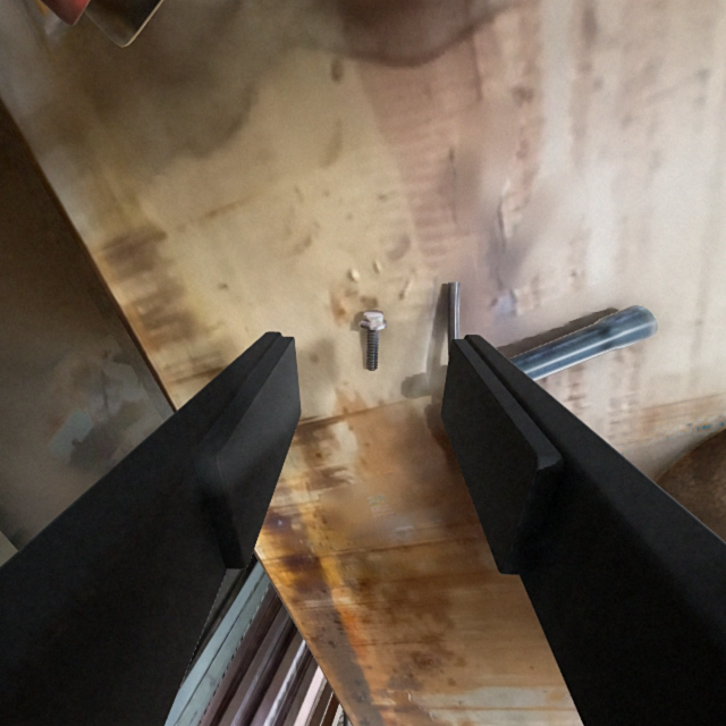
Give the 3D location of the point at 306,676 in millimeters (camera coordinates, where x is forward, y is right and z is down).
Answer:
(1010, -188, 1052)

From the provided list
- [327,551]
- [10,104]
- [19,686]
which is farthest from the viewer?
[327,551]

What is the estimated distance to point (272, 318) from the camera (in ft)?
0.472

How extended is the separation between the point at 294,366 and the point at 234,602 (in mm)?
1495

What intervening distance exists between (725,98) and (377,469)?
196mm

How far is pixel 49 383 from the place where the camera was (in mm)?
1409

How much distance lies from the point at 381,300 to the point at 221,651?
1.432 meters

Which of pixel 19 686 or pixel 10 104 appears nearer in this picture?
pixel 19 686

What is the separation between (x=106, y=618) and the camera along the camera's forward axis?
0.024 meters

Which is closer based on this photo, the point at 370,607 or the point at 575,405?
the point at 575,405

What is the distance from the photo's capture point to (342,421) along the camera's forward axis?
0.159 meters

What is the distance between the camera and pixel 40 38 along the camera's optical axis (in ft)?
0.383

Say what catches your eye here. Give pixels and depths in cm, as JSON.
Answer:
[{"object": "metal socket wrench", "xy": [630, 334], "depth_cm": 11.2}, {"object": "flange bolt", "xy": [372, 322], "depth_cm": 12.8}]

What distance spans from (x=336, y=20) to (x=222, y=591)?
5.066ft

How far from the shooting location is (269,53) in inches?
4.32

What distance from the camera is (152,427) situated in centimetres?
142.1

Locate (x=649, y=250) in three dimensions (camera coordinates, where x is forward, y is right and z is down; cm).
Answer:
(11.6, 11.0, -4.4)

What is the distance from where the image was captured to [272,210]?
0.128 metres
